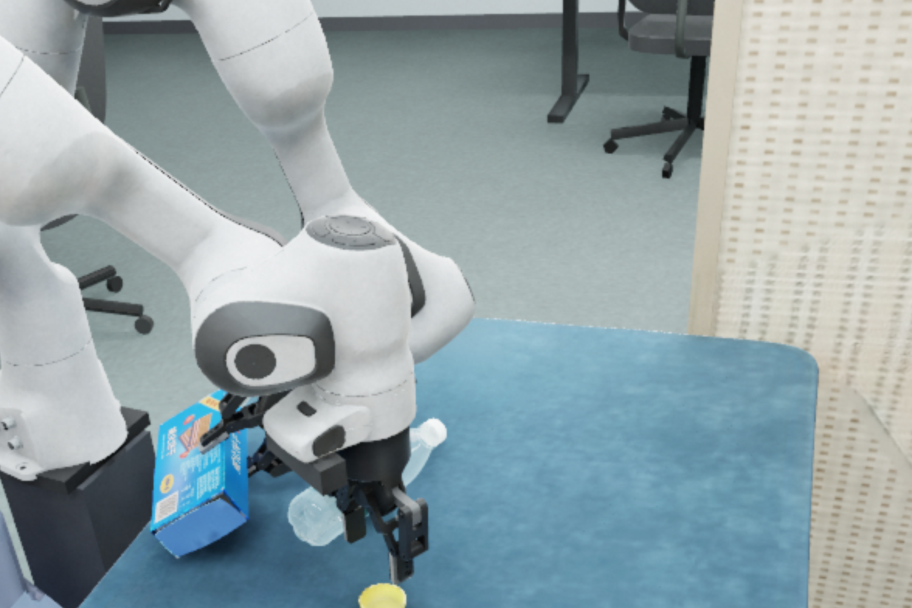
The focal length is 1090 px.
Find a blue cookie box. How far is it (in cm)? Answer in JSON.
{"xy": [194, 521], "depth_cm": 115.7}
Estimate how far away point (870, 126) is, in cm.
130.8
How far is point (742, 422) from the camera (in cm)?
131.2
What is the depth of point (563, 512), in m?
1.198
